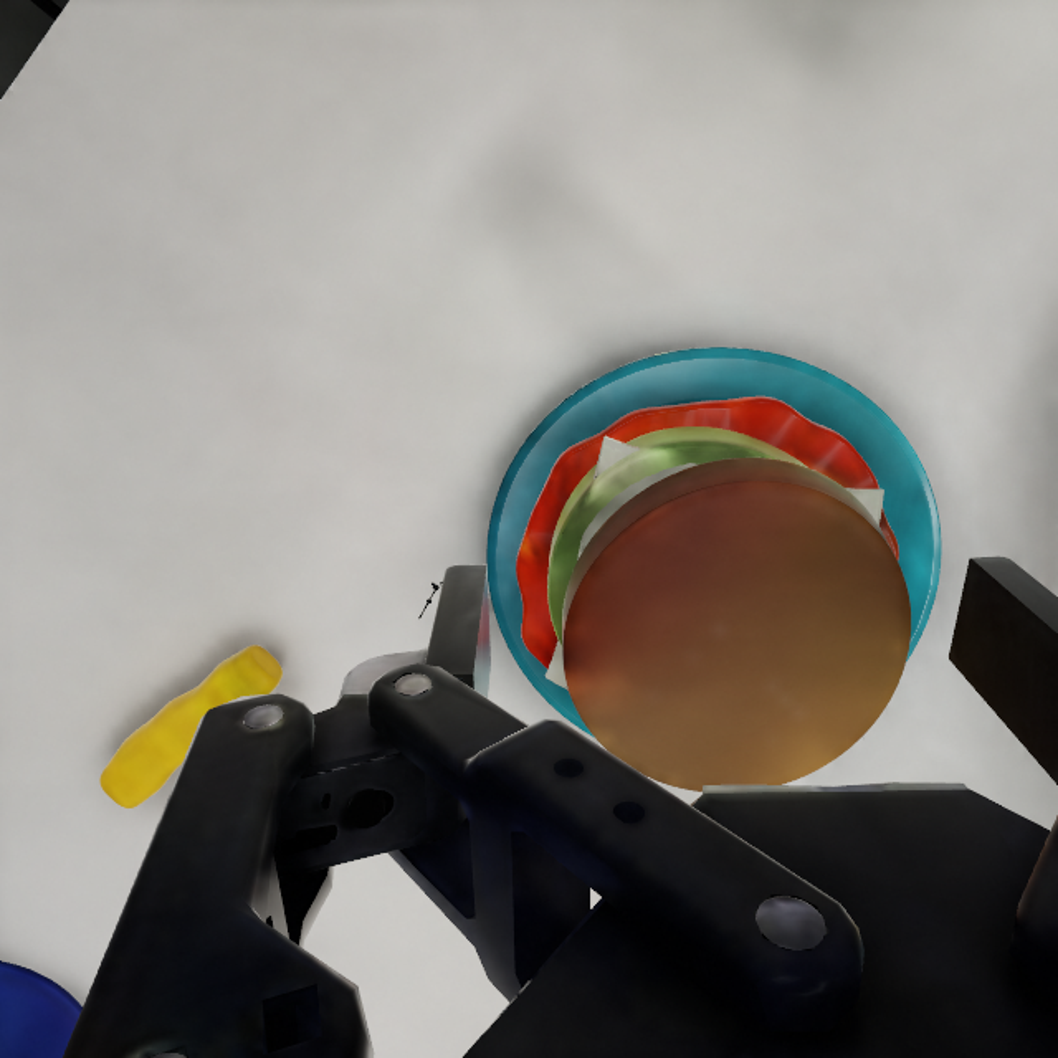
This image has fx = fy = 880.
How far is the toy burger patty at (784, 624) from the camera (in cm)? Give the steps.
Physical size: about 6.6 cm
Opposite edges: (562, 624), (910, 624)
Size in pixels = 910 - 562 = 348 px
Distance = focal length * physical size / size in pixels = 880 * 6.6 / 348 = 16.7 cm
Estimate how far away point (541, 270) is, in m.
0.193
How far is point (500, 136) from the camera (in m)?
0.186
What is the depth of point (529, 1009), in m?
0.073
